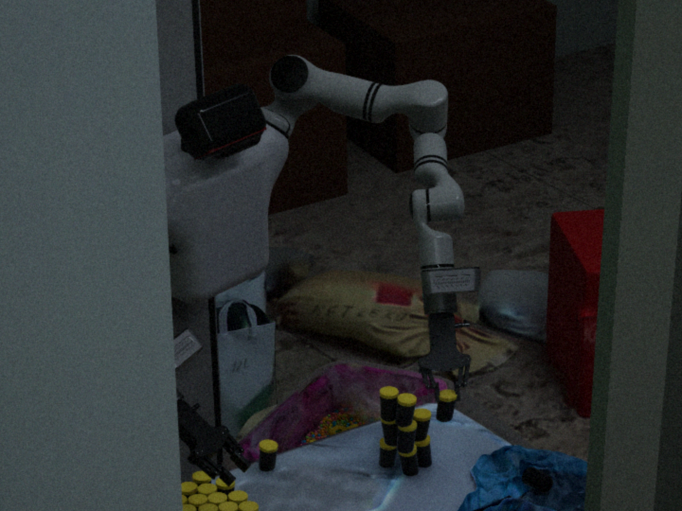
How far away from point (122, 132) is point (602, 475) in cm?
109.6

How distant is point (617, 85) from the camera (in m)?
2.12

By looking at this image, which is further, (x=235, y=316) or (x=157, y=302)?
(x=235, y=316)

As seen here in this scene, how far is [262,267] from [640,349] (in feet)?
4.10

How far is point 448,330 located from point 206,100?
0.56 meters

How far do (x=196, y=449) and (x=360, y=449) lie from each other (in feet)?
1.39

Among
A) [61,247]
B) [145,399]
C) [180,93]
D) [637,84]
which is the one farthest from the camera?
[180,93]

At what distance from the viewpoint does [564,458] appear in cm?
306.6

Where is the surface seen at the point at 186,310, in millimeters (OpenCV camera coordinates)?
(-292, 104, 3542)

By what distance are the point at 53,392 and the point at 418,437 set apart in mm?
1710

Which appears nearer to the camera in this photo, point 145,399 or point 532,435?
point 145,399

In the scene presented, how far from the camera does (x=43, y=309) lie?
1.47 meters

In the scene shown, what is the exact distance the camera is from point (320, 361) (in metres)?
4.93

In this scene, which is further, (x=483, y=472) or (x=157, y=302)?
(x=483, y=472)

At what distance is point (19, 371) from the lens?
1.48 metres

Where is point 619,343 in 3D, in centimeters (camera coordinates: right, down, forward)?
(33.4, 10.6, 225.0)

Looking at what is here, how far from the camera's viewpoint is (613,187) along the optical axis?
2.17m

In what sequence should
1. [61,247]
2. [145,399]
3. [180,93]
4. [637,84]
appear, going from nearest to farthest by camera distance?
1. [61,247]
2. [145,399]
3. [637,84]
4. [180,93]

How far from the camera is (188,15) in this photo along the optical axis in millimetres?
3299

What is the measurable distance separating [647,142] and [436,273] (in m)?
1.00

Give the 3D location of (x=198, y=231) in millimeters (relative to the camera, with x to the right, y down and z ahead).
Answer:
(-245, -42, 3229)

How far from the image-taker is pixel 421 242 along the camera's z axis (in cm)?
317.6

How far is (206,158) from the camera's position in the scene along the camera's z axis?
3.15m
